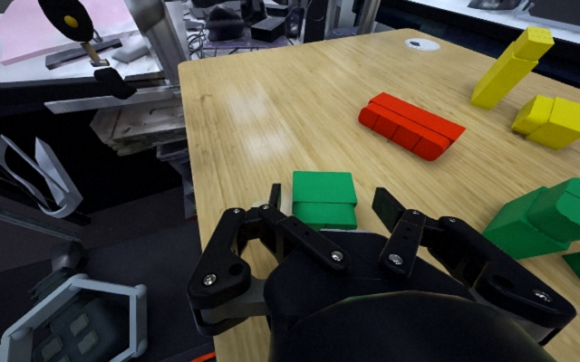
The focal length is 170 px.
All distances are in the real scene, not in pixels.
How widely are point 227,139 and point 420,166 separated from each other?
0.276m

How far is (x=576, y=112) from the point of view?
10.02 inches

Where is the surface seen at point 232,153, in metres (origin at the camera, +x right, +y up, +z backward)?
(-0.082, 0.039, -0.247)

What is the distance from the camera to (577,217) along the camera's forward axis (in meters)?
0.128

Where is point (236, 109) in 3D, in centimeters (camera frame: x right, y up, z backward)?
(-9.5, 12.9, -31.1)

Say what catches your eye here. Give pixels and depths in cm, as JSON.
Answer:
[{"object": "white disc", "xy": [430, 45], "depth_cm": 49.6}, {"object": "yellow block", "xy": [560, 130], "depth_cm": 24.0}, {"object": "red block", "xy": [437, 129], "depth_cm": 23.0}]

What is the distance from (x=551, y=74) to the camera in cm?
45.9

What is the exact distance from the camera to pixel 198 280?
67mm

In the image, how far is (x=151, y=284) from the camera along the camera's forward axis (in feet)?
0.737

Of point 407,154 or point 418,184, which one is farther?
point 407,154

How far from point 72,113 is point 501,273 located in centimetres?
121.1

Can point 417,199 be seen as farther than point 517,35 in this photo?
No

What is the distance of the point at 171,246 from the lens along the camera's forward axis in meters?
0.252

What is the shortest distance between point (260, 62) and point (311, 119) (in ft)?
0.838

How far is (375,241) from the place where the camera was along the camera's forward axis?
3.60 inches

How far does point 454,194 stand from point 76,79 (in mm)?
498

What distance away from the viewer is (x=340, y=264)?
0.069 metres
